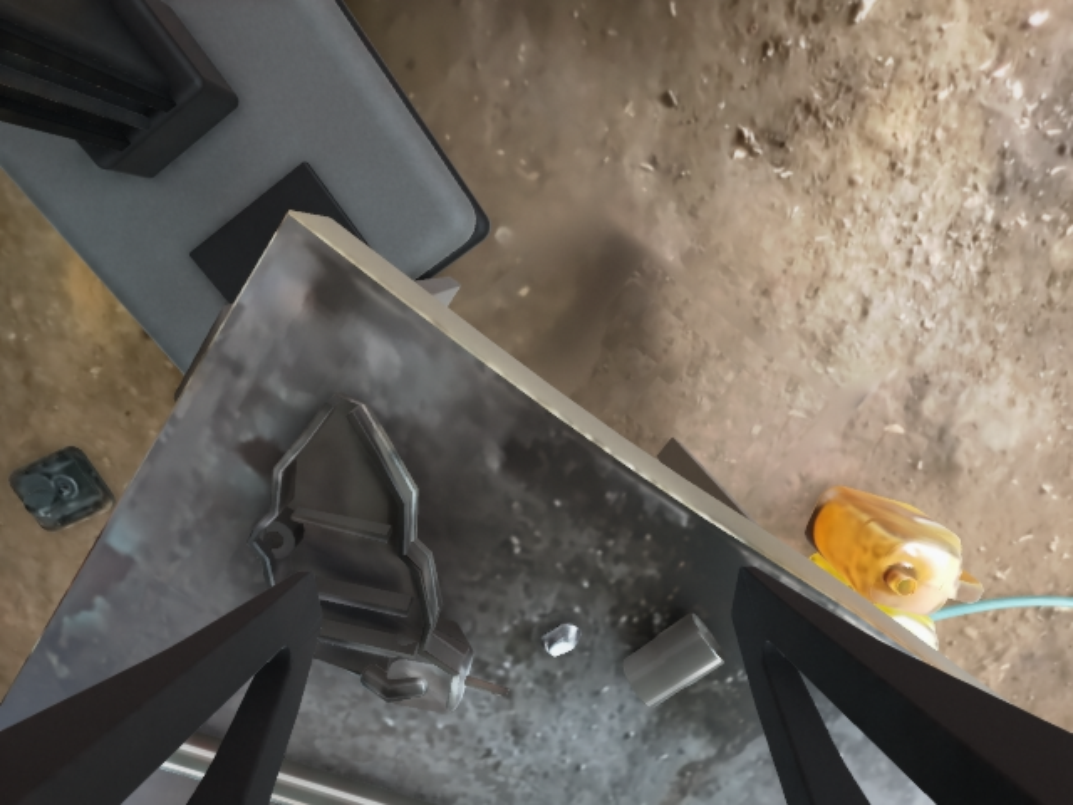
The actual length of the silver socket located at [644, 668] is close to 4.3 cm.
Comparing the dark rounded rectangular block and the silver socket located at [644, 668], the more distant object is the dark rounded rectangular block.
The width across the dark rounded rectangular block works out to 13.7 cm.
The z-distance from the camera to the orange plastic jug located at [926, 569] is 81.9 cm.
